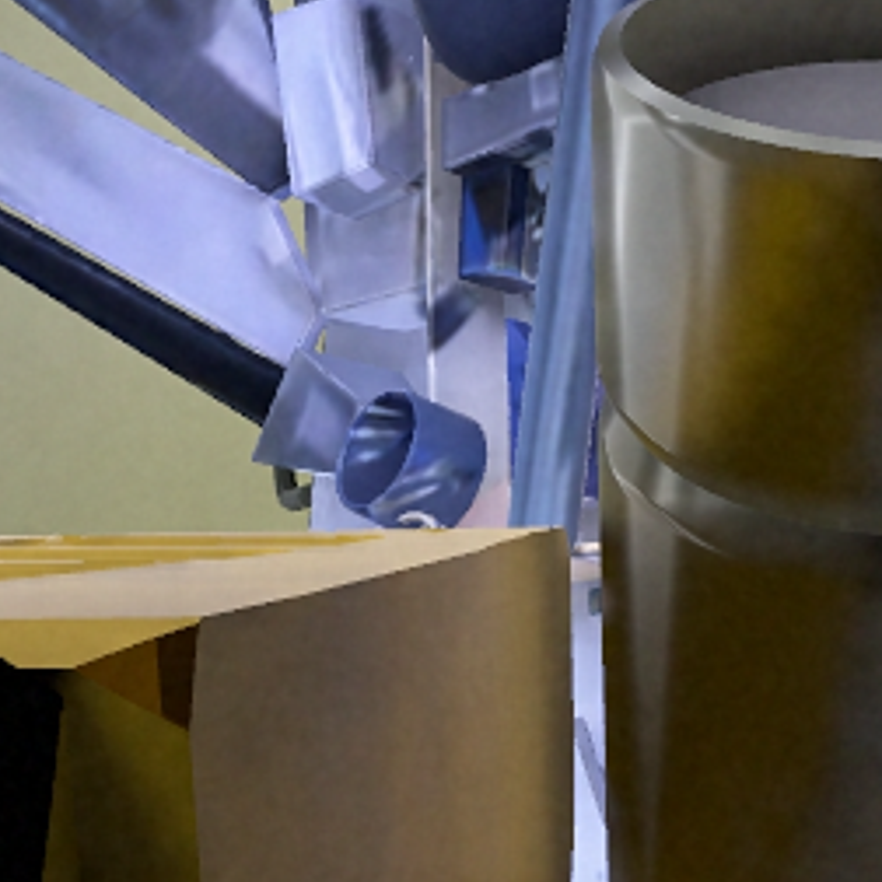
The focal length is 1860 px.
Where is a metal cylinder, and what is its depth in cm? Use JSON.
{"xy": [876, 365], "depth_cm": 5.4}
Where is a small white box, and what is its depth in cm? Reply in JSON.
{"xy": [355, 99], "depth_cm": 45.9}
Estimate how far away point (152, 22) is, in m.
0.475
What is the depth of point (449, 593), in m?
0.034
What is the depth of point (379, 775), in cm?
2.6
